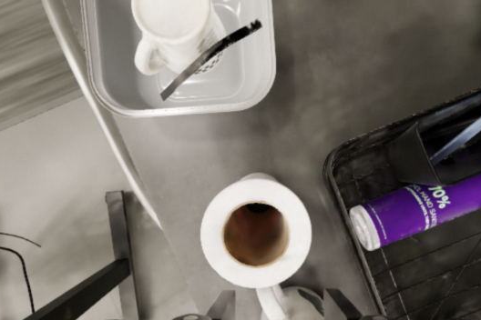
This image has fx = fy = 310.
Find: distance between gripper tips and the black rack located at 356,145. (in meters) Roughly 0.201 m.
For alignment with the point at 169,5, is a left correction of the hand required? Yes.
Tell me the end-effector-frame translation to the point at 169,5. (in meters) Left: 0.096 m, up: 0.235 m and forward: 0.135 m.
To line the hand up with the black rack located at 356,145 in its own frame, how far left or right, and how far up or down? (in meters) Right: 0.079 m and up: 0.106 m.
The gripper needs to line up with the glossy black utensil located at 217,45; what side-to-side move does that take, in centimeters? Left: 5.6 cm.
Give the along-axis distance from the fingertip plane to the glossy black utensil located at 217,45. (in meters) Roughly 0.165 m.
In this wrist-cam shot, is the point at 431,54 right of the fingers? Yes.
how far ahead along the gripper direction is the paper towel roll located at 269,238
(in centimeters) Roughly 10.9 cm.
